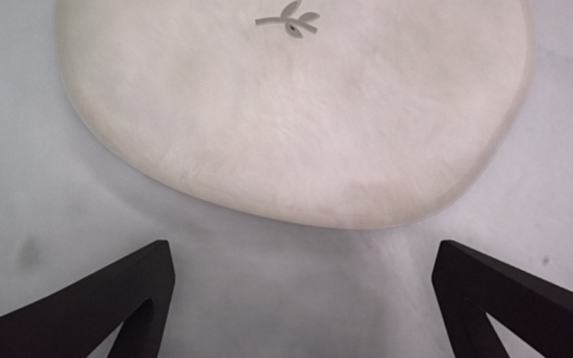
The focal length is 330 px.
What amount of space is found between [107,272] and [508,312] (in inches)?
2.94

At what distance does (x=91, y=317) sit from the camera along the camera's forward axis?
5.3 centimetres

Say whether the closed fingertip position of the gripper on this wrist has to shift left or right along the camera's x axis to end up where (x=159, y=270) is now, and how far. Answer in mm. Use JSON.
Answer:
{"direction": "left", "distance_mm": 35}

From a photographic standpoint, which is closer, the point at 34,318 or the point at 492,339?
the point at 34,318

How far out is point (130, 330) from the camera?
7.3 cm

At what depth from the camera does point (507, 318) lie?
6.1 centimetres

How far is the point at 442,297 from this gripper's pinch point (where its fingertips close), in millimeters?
37

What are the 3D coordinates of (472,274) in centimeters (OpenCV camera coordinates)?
(4.0, 2.1, 7.1)

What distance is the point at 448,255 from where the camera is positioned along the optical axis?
8.1 centimetres

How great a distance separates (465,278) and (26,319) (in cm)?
8.1

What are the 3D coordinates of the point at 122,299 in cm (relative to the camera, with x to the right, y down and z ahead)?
(-3.1, 2.3, 6.2)

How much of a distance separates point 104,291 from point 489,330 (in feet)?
0.261

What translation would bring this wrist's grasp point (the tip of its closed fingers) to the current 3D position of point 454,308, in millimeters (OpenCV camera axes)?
(35, 9, -10)

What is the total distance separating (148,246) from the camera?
0.078 m

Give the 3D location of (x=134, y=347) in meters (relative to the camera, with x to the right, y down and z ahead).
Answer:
(-0.033, 0.036, 0.071)

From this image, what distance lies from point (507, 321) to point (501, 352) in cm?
1.6

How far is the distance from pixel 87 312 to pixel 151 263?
0.073 feet

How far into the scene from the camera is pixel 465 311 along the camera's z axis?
76 millimetres

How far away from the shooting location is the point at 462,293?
7.5 centimetres

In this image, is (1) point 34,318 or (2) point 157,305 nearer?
(1) point 34,318

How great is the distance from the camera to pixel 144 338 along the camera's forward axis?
7.2 centimetres

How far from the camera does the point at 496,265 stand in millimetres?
66
